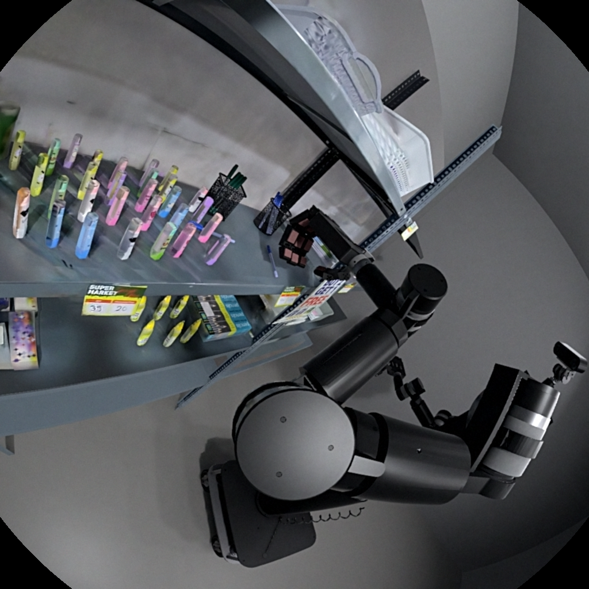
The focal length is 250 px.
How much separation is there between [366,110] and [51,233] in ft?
1.694

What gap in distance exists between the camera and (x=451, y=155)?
58.56 inches

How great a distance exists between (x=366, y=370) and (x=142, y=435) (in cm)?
146.9

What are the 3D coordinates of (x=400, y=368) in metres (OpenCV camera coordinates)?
(0.600, 0.423, 1.319)

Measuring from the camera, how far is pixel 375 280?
0.465m

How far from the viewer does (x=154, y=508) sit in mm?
874

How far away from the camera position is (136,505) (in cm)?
81.6

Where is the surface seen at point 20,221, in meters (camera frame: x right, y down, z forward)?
(-0.358, -0.095, 0.181)

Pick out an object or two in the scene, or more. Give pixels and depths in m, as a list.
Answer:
- yellow price tag (96,296): 0.292 m

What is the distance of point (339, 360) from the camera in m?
0.310

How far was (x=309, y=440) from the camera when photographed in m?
0.174

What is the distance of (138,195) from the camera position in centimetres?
45.0

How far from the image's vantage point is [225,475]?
3.209 feet

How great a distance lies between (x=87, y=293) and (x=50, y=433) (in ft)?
4.156

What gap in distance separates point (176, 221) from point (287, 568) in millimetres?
2077

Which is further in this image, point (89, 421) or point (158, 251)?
point (89, 421)

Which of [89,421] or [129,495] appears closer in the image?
[129,495]

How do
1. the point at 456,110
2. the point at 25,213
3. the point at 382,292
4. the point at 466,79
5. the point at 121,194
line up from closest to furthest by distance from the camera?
the point at 25,213
the point at 121,194
the point at 382,292
the point at 466,79
the point at 456,110
